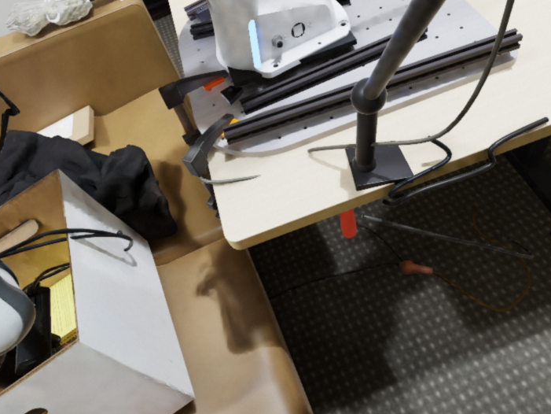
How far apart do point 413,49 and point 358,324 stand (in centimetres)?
80.7

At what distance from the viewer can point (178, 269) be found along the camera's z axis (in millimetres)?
890

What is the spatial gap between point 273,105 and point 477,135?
293 mm

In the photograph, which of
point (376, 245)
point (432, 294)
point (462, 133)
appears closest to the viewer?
point (462, 133)

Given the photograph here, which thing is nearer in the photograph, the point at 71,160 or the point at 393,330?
the point at 71,160

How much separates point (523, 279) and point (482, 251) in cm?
13.1

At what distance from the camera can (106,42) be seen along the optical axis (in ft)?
3.682

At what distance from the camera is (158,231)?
2.945 feet

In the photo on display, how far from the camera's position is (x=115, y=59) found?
1.163 metres

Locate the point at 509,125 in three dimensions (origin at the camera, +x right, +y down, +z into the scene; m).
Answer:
(0.302, -0.105, 0.534)

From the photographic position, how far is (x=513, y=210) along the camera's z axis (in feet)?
4.232

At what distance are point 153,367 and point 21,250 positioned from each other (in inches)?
9.71

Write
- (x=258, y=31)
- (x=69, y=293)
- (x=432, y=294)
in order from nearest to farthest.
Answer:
(x=258, y=31), (x=69, y=293), (x=432, y=294)

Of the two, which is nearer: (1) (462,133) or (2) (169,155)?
(1) (462,133)

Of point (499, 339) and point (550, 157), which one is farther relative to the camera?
point (550, 157)

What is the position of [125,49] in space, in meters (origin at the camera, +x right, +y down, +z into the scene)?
(-0.408, -0.428, 1.153)

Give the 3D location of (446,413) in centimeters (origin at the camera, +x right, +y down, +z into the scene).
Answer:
(42.8, 51.6, 102.7)

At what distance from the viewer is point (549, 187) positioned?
3.728 ft

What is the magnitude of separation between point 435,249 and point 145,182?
0.869 m

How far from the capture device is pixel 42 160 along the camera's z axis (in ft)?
3.258

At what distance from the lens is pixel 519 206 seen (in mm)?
1293

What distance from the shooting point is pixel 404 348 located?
3.722 feet

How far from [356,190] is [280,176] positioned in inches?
4.29
